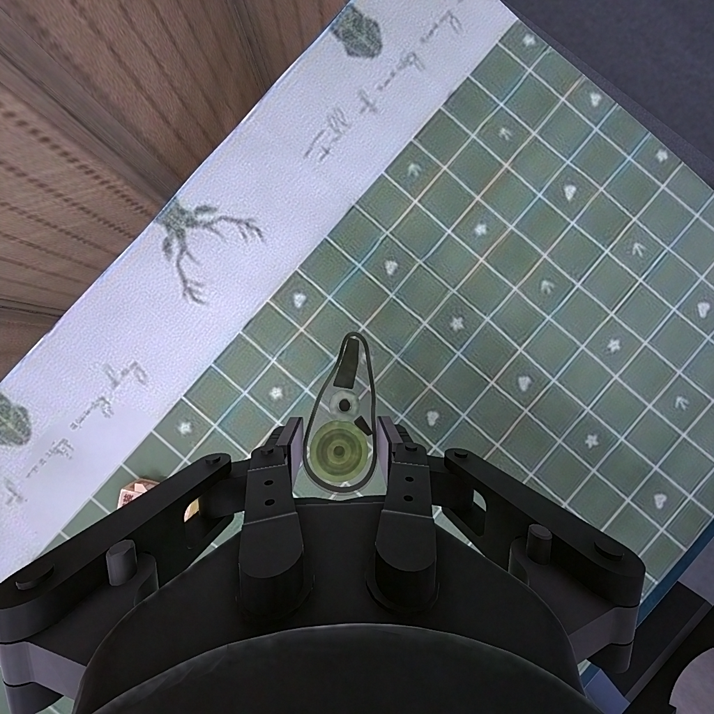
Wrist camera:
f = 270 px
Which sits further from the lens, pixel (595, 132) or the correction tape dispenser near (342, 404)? pixel (595, 132)
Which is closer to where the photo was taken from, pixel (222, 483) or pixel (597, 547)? pixel (597, 547)
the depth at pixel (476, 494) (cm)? 29.9 cm
